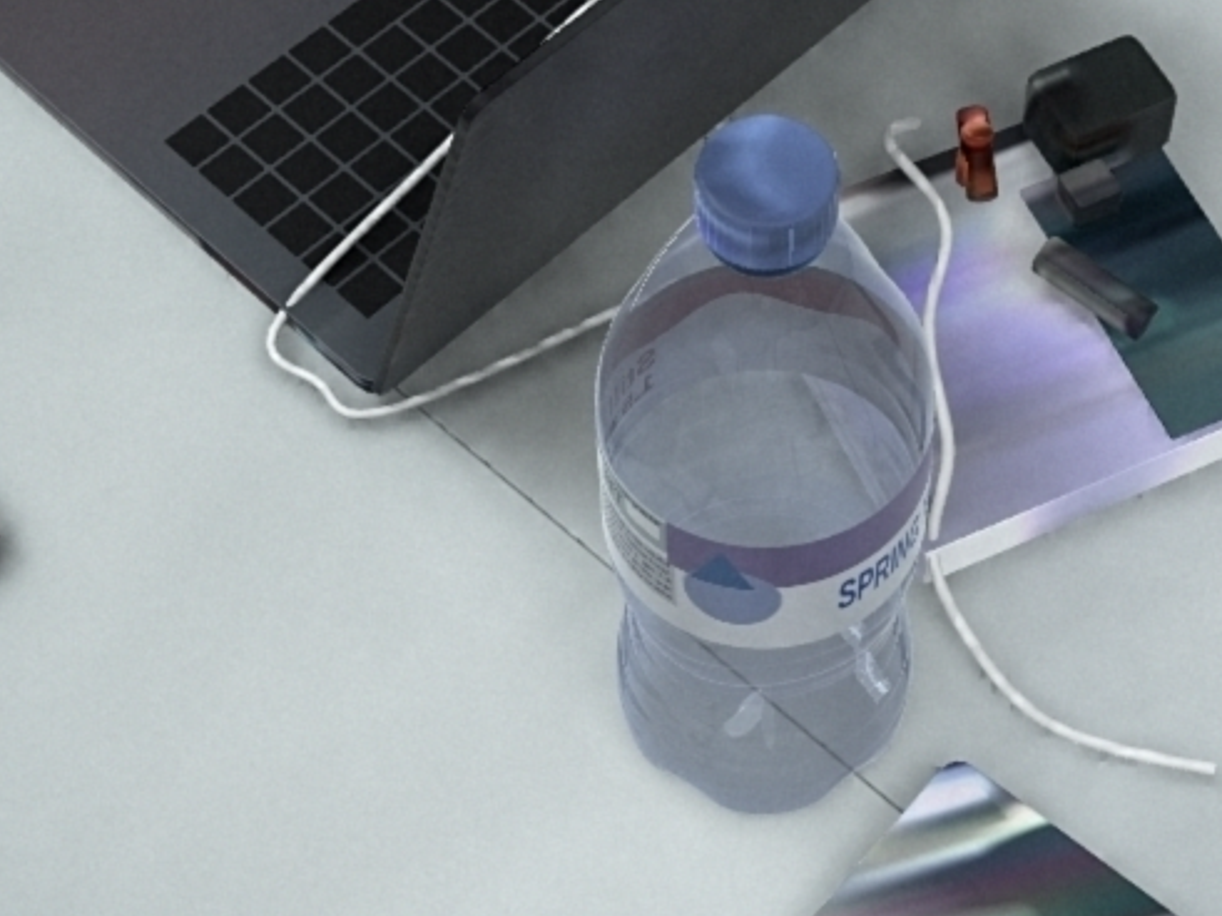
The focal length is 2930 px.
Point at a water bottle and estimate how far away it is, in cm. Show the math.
Pixel: (795, 655)
Edge pixels: (597, 464), (930, 464)
Apparent span = 930 - 597 = 333 px
Real span: about 9.6 cm
Depth = focal length * real span / apparent span = 2930 * 9.6 / 333 = 84.5 cm
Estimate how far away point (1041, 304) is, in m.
1.088
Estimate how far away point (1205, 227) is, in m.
1.107
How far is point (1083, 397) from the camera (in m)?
1.066
